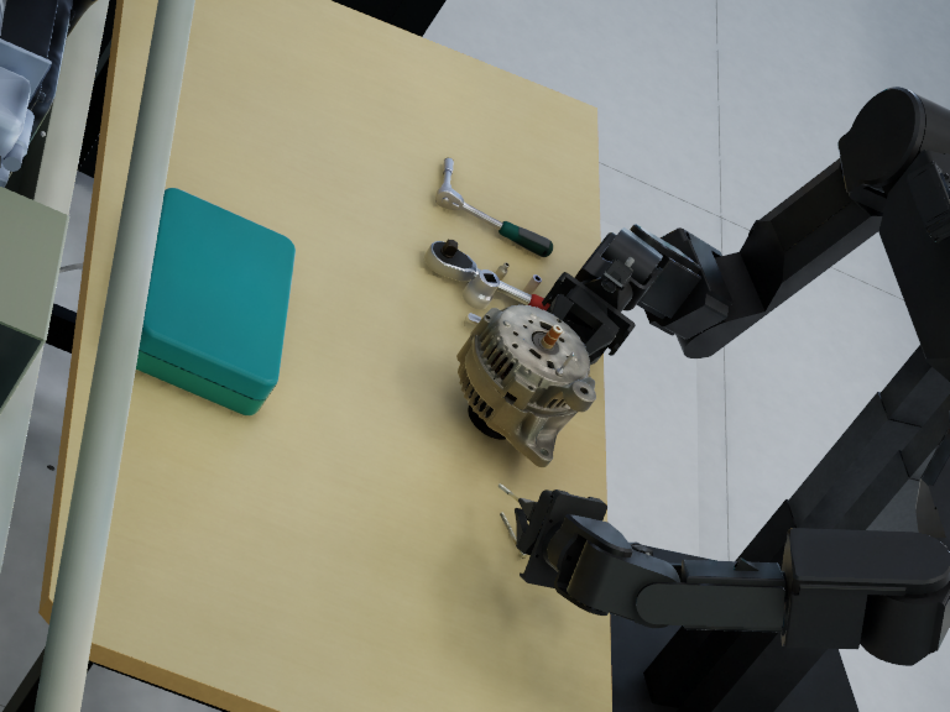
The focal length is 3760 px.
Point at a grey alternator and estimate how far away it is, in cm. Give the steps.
Location: (531, 441)
Opposite edges: (457, 370), (555, 440)
Apparent size = √((555 − 457)² + (440 − 370)²) = 120 px
Physical size ≈ 13.3 cm
Distance from the camera = focal length × physical size ÷ apparent size = 3760 × 13.3 ÷ 120 = 416.7 cm
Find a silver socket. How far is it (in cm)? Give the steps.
Location: (483, 283)
Opposite edges: (470, 305), (493, 273)
Apparent size = √((493 − 470)² + (305 − 273)²) = 39 px
Physical size ≈ 4.6 cm
Distance from the camera = focal length × physical size ÷ apparent size = 3760 × 4.6 ÷ 39 = 443.5 cm
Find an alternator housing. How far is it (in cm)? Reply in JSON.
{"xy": [531, 382], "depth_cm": 405.4}
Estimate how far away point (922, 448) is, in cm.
438.4
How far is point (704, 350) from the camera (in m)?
4.60
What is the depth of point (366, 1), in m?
5.07
